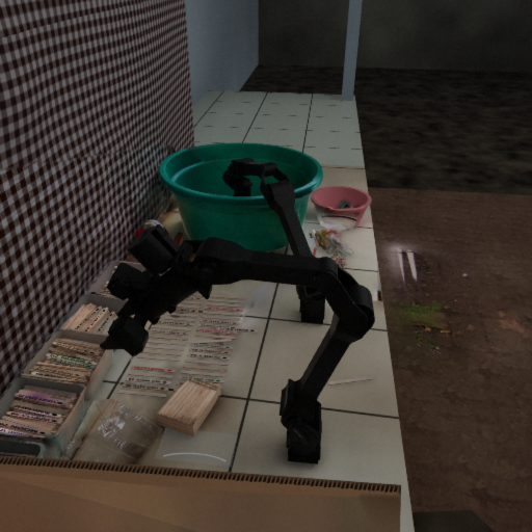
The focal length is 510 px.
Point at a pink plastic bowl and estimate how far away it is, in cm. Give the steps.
Location: (350, 206)
Endpoints: (315, 208), (366, 208)
Apparent size = 366 − 315 = 51 px
Real size ≈ 18.8 cm
Depth = focal length × real size ÷ apparent size = 510 × 18.8 ÷ 51 = 188.0 cm
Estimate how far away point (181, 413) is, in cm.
109.0
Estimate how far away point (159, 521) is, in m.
0.670
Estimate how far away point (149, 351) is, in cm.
130.7
